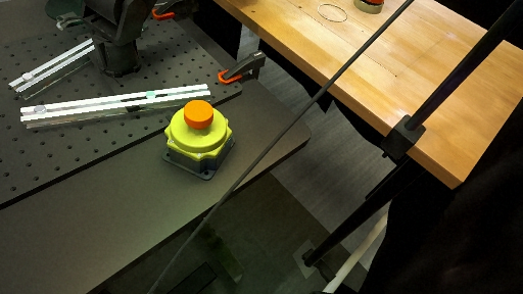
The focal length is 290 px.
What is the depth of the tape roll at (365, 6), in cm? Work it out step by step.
Real size ≈ 6.9 cm
Opposite edges: (355, 6), (381, 8)
Size in the image = sqrt((381 - 355)^2 + (8 - 6)^2) = 26 px
Distance = focal length * real size / size in the image = 290 * 6.9 / 26 = 77.0 cm
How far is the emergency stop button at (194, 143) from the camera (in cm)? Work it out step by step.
Real size ≈ 10.1 cm
Opposite edges: (179, 168), (216, 109)
Size in the image = sqrt((216 - 179)^2 + (168 - 109)^2) = 70 px
Distance = focal length * real size / size in the image = 290 * 10.1 / 70 = 41.8 cm
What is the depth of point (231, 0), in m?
0.71
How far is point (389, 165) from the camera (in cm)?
162.2
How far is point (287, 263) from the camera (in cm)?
121.9
